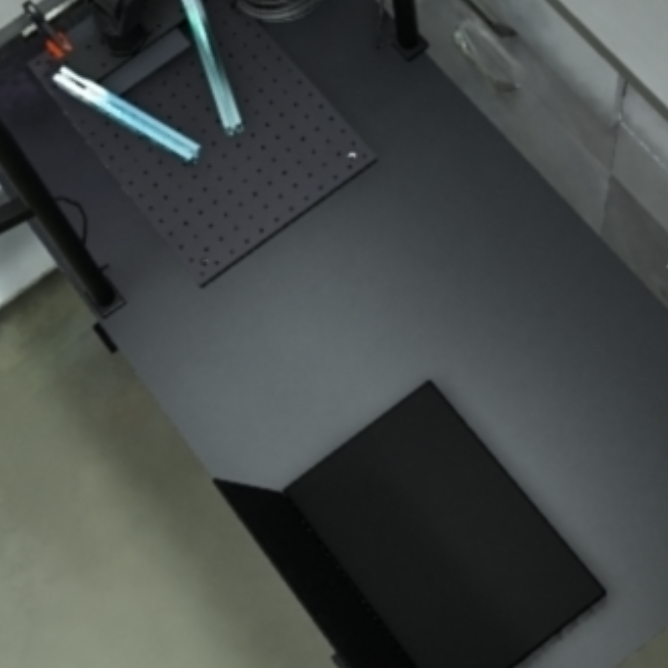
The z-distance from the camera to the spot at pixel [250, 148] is 2.03 metres.
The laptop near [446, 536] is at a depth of 1.83 metres.
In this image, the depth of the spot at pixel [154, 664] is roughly 2.78 metres.
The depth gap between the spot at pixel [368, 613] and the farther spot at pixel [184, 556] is 1.05 metres.
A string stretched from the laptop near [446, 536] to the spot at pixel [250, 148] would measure 0.61 metres.
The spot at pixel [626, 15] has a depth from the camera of 2.10 metres.
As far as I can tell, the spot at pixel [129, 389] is 2.96 metres from the camera.
